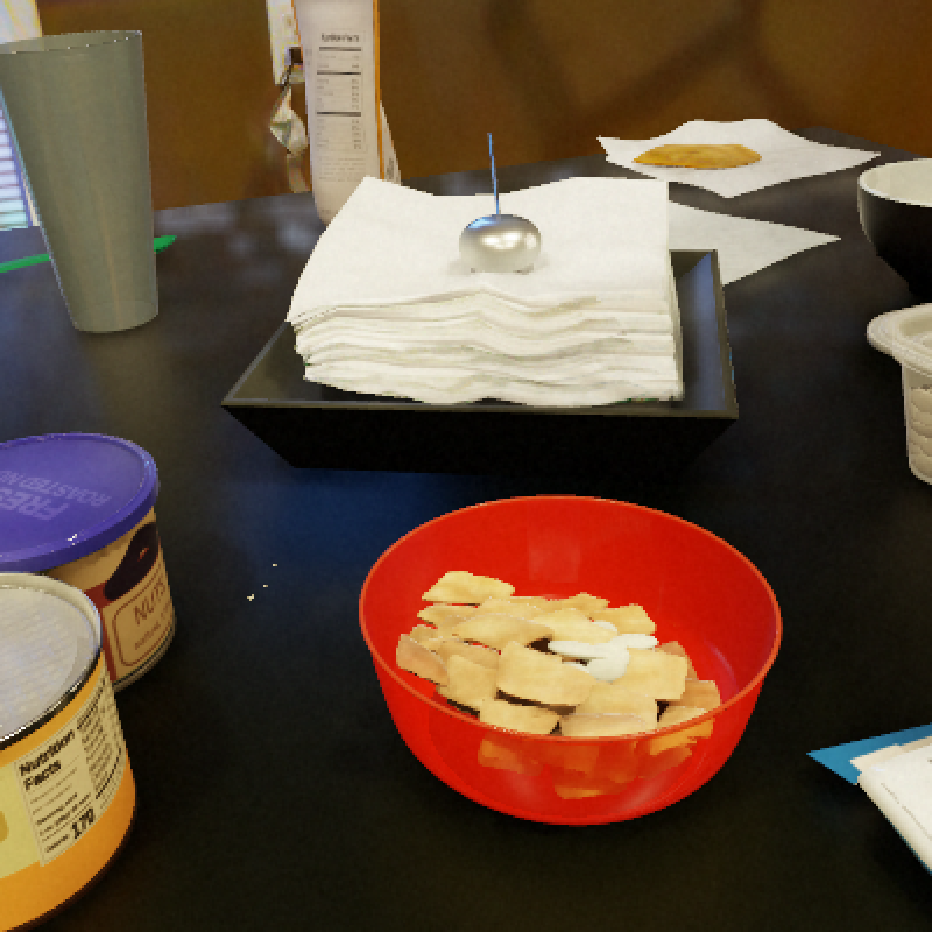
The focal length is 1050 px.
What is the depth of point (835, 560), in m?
0.395
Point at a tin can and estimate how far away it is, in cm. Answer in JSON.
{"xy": [24, 786], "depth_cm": 26.0}
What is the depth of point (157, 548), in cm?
37.0
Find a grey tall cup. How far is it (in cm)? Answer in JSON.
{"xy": [106, 178], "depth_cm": 62.9}
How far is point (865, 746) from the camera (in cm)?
29.7
